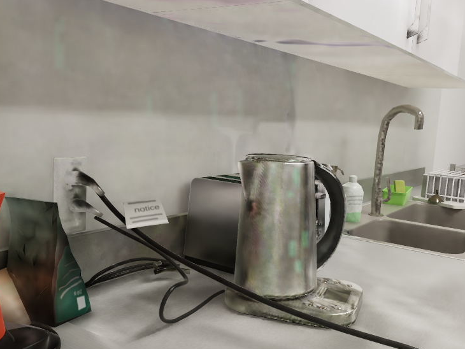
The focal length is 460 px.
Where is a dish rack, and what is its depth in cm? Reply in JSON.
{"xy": [455, 206], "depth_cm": 186.0}
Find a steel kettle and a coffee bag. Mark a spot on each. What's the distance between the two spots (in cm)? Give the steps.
Steel kettle: pixel (271, 204), depth: about 72.7 cm
Coffee bag: pixel (28, 265), depth: about 66.9 cm
Gap in the image plane: about 35.9 cm
Depth gap = 72.7 - 66.9 = 5.8 cm
Total distance = sqrt(gap in the image plane^2 + depth gap^2) = sqrt(35.9^2 + 5.8^2) = 36.4 cm
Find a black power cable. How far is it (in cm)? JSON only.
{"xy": [205, 272], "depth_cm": 68.9}
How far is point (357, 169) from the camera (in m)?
1.82
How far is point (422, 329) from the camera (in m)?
0.73
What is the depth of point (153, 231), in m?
0.93
